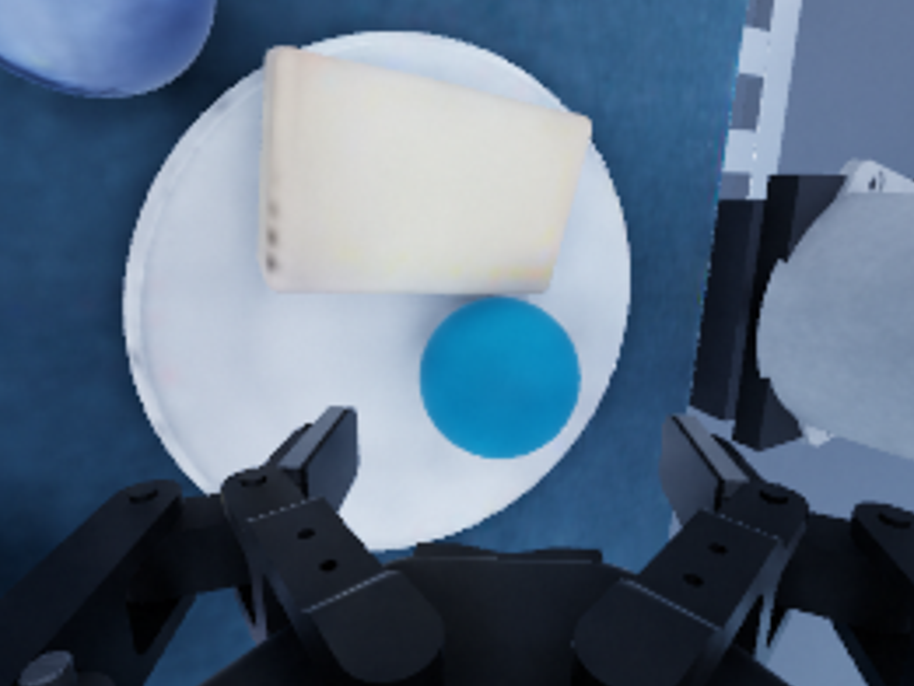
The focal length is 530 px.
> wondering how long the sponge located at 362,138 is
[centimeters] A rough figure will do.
11 cm
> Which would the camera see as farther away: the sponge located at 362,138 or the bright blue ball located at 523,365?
The bright blue ball
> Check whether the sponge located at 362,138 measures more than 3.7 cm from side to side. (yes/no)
Yes
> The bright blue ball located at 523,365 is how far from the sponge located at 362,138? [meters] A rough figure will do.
0.09 m
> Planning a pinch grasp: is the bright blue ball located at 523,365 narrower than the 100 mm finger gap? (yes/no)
Yes
